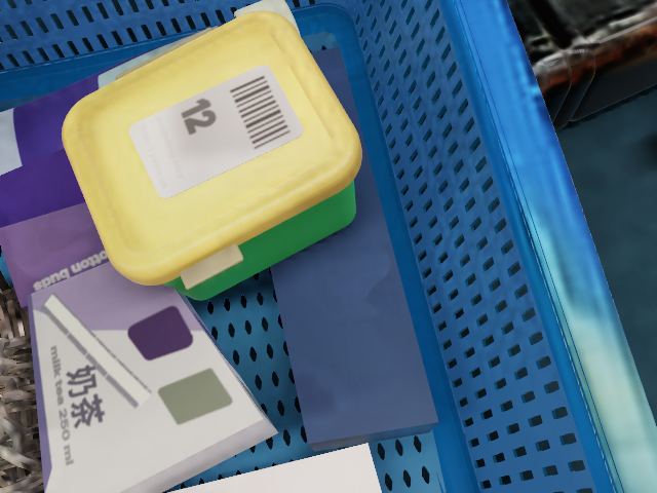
viewer distance to the yellow lidded tub located at (155, 182) (meters) = 0.220
further back: pixel (470, 449) or pixel (319, 165) = pixel (470, 449)
distance from camera to pixel (394, 53) (meters) = 0.294
